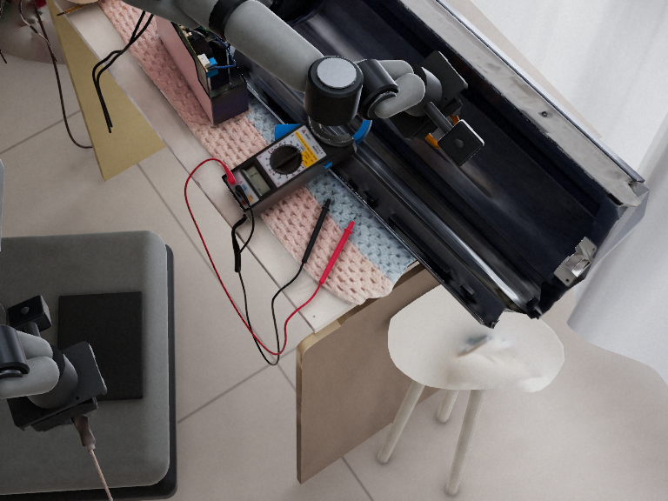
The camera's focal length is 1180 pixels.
**Question:** closer to camera: the spot at (428, 136) or the screwdriver located at (85, 437)?
**Answer:** That would be the screwdriver located at (85, 437).

**Question:** Compute the depth of the black meter test probe located at (322, 216) in camera coordinates.
**Answer:** Estimated at 1.56 m.

**Question:** From where this photo was taken, how far away is the white stool located at (457, 476)?
**Answer:** About 2.06 m from the camera.

**Question:** What is the distance between the spot at (533, 298) and the screwdriver located at (85, 437), measured point to point?
**Answer:** They're about 0.58 m apart.

**Question:** how much behind the spot at (496, 306) is the spot at (322, 406)
**Answer:** My estimate is 0.32 m.

**Question:** depth from camera for the spot at (533, 298)
**Answer:** Somewhere near 1.51 m.

**Question:** What distance separates the spot at (337, 340) from the camera?
**Answer:** It's 1.58 m away.

